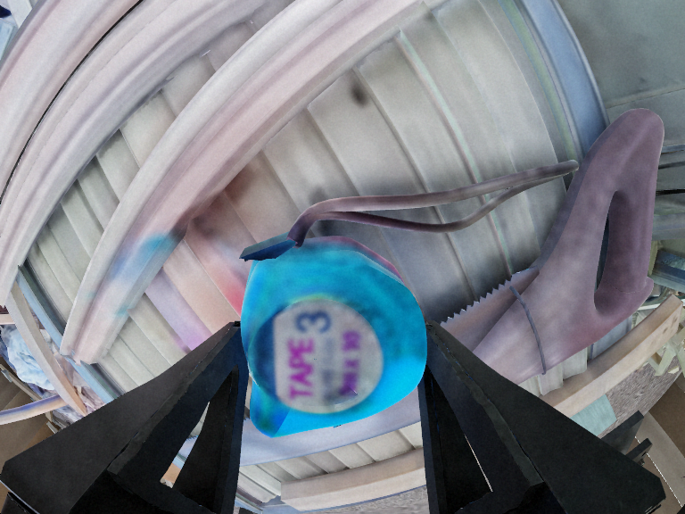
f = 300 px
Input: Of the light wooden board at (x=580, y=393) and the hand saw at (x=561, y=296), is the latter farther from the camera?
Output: nope
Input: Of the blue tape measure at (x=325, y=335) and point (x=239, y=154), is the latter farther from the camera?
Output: yep
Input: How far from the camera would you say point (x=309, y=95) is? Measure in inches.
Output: I'd estimate 3.6 in.
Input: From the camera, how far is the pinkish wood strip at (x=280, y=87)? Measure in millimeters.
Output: Depth: 86 mm.
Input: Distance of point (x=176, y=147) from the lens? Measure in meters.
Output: Its depth is about 0.089 m.
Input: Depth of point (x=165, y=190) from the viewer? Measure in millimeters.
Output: Somewhere near 95 mm.
